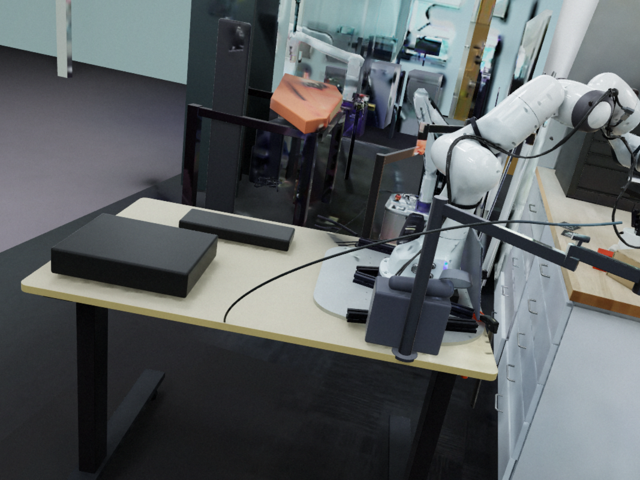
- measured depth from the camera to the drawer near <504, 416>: 2.05 meters
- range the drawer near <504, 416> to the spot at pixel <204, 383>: 1.17 meters
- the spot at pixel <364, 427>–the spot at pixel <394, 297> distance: 1.14 meters
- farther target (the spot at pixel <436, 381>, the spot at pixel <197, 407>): the spot at pixel <197, 407>
